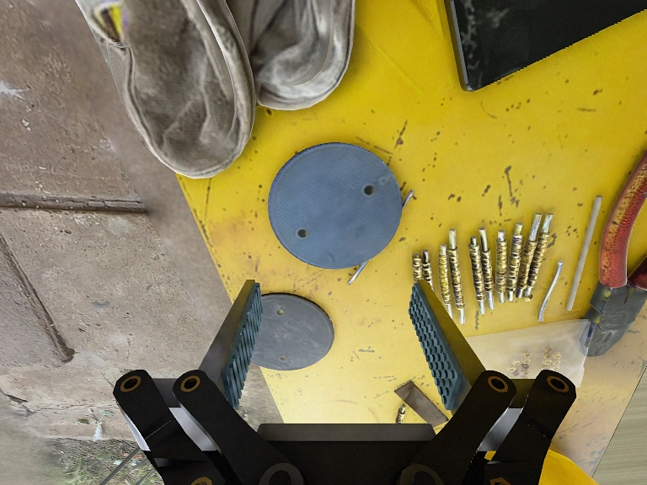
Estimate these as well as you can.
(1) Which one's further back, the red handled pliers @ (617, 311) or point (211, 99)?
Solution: the red handled pliers @ (617, 311)
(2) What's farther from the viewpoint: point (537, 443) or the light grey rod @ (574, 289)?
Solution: the light grey rod @ (574, 289)
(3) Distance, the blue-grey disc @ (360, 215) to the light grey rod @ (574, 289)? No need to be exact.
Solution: 7 inches
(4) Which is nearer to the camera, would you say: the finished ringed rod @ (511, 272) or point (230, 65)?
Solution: point (230, 65)
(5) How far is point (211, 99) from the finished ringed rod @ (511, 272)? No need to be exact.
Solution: 9 inches
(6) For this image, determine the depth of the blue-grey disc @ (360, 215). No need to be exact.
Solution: 7 inches
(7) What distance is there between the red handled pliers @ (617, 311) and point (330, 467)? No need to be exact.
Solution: 10 inches
